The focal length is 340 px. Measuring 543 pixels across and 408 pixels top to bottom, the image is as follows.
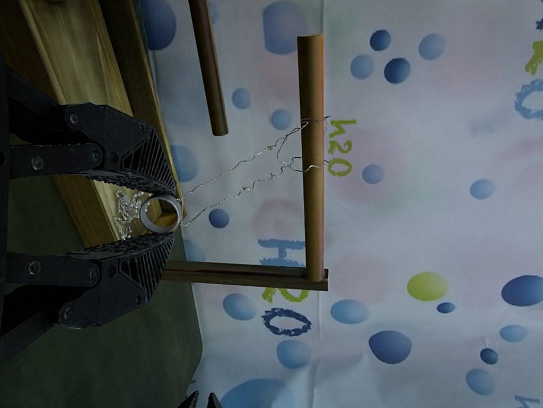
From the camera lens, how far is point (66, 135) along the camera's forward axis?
0.399 feet

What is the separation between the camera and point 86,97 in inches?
13.71

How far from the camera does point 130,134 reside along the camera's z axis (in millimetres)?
142

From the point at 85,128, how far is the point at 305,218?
8.33 inches

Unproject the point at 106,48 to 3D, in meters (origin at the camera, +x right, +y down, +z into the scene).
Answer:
(-0.183, -0.172, 0.376)

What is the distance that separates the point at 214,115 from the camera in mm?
326

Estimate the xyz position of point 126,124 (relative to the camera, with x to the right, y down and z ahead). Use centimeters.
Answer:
(-5.9, -3.2, 13.9)

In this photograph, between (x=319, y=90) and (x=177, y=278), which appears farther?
(x=177, y=278)

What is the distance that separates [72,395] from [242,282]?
201mm

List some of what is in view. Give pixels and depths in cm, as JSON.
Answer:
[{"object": "silver ring pendant", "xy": [172, 227], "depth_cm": 19.1}]

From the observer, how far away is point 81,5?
0.34m

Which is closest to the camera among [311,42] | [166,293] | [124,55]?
[311,42]

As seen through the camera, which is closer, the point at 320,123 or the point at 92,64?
the point at 320,123

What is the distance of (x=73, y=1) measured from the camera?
330 millimetres

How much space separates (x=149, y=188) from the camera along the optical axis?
0.18 m

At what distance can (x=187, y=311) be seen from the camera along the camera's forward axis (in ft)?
1.97

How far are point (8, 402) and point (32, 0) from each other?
0.33 metres

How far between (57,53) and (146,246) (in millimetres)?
256
